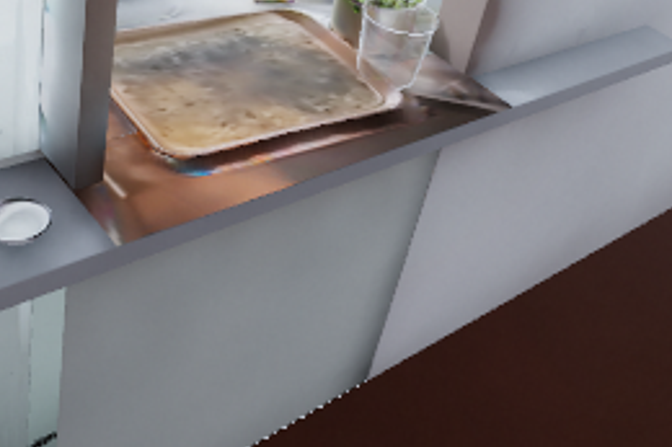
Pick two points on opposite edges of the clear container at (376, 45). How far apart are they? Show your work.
True size ≈ 11.3 cm
Edges: (362, 31), (426, 50)
Apparent size = sqrt((426 - 362)^2 + (50 - 31)^2) = 67 px
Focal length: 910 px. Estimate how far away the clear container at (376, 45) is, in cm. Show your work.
Depth = focal length * true size / apparent size = 910 * 11.3 / 67 = 153.5 cm
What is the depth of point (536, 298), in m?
2.486
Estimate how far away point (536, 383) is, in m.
2.220
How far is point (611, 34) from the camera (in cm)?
200.6
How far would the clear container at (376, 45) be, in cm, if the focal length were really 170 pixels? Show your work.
Depth = focal length * true size / apparent size = 170 * 11.3 / 67 = 28.7 cm
